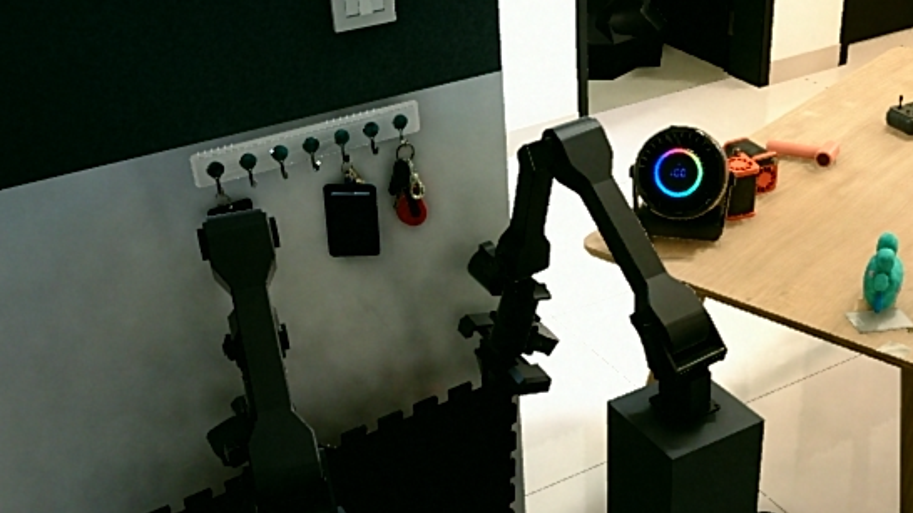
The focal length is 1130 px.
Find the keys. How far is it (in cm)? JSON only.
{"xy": [415, 208], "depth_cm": 163.5}
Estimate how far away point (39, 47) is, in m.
1.300
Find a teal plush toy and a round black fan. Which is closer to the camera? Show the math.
Teal plush toy: pixel (880, 286), depth: about 163.0 cm
Round black fan: pixel (676, 174), depth: about 183.2 cm
Comparison: 163.0 < 183.2
Closer: teal plush toy
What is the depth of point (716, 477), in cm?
138.8
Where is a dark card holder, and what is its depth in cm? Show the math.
Position in the image: (353, 209)
Endpoints: (326, 212), (377, 207)
Span in pixels = sqrt((377 - 326)^2 + (212 - 207)^2) = 51 px
Physical span: about 7.2 cm
Depth = focal length * physical span / span in pixels = 1130 * 7.2 / 51 = 159.5 cm
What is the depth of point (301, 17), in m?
1.444
